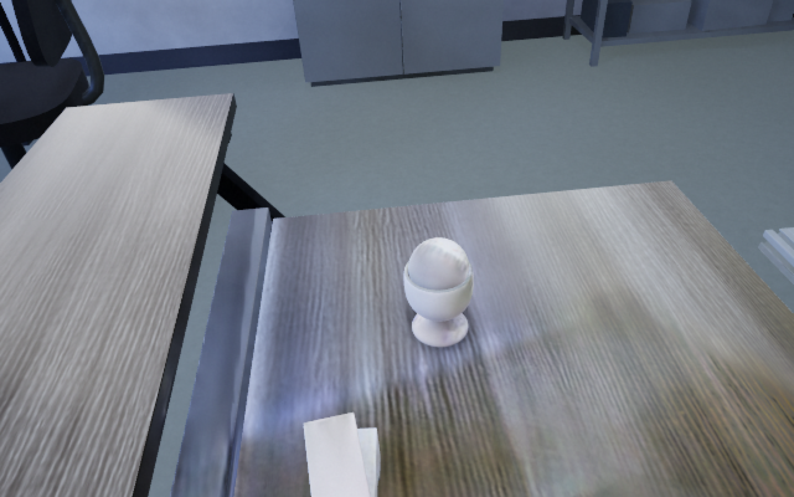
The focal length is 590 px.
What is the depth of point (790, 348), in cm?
41.1
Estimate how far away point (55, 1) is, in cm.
147.9
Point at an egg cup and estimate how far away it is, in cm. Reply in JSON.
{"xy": [434, 316], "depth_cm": 40.5}
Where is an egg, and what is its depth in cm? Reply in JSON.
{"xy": [434, 256], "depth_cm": 39.0}
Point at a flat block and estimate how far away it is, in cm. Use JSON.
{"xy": [335, 471], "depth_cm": 30.3}
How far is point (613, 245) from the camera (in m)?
0.514
